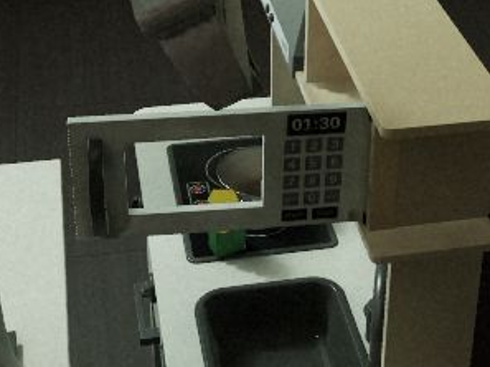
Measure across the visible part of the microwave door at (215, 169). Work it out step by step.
Real size ≈ 26.0 cm
Edges: (72, 179), (369, 159)
Apparent size = √((369 − 72)² + (179 − 159)²) = 298 px
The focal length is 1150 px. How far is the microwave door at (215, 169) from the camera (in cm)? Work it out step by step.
Distance = focal length × real size ÷ apparent size = 1150 × 26.0 ÷ 298 = 100.3 cm
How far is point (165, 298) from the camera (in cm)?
136.3
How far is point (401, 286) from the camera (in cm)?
110.1
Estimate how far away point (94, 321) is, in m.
2.135
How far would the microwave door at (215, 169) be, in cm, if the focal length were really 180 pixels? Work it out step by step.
Distance = focal length × real size ÷ apparent size = 180 × 26.0 ÷ 298 = 15.7 cm
